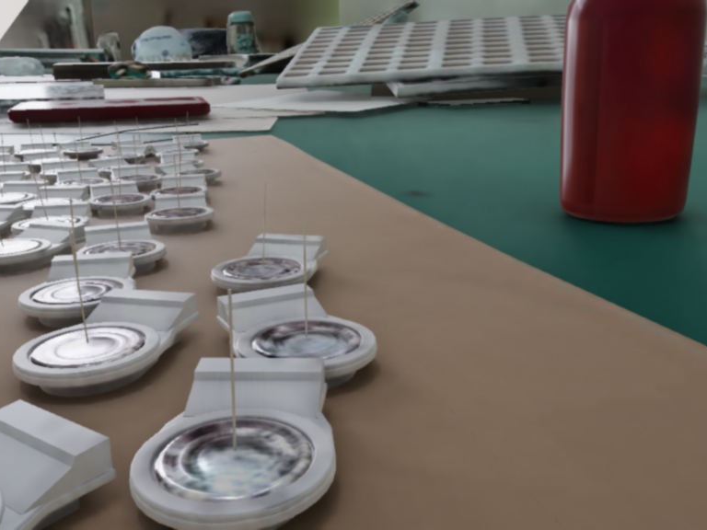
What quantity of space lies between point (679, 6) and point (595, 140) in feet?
0.135

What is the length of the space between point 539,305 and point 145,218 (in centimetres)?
12.2

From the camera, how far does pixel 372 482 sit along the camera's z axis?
0.073m

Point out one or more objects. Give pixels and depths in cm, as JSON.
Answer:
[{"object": "white paddle-shaped component", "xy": [110, 332], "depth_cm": 10.4}, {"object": "red plastic glue bottle", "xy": [627, 44], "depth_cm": 19.2}, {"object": "red phone", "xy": [98, 109], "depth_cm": 55.5}]

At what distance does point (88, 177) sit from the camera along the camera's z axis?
27.6 cm

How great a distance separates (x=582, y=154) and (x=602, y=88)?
2.0cm

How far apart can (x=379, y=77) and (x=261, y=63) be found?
481 millimetres

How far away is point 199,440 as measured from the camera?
0.072 m

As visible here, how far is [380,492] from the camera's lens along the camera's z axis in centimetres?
7.1

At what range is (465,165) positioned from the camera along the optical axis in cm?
34.4

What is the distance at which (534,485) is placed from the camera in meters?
0.072

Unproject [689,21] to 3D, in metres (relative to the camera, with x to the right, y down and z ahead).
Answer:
(0.093, -0.068, 0.191)

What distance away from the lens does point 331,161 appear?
1.210ft

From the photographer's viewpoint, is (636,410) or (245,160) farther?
(245,160)

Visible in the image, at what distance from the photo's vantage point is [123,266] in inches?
5.49

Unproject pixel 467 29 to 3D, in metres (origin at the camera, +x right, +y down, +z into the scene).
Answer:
(0.138, -0.287, 0.828)

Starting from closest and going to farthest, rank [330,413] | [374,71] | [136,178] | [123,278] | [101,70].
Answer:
[330,413] < [123,278] < [136,178] < [374,71] < [101,70]

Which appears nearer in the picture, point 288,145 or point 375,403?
point 375,403
